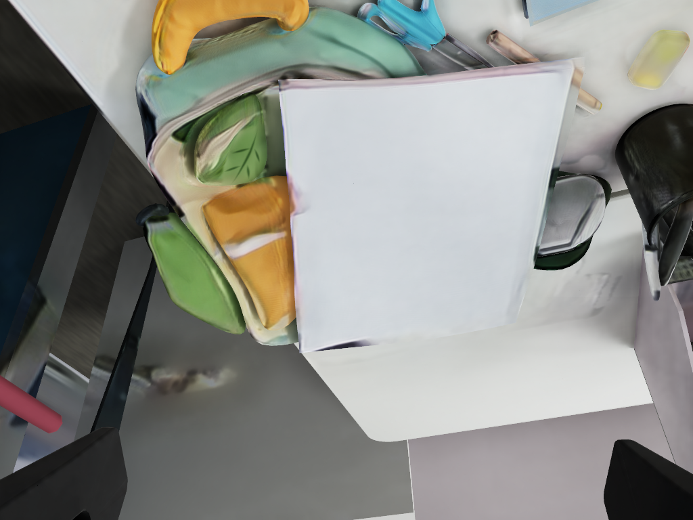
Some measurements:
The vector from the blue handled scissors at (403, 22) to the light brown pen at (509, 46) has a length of 7.8 centimetres.
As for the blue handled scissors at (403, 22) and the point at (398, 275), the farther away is the point at (398, 275).
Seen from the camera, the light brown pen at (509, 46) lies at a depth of 43.2 centimetres.
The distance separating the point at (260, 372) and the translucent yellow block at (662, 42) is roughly 101.7 centimetres.
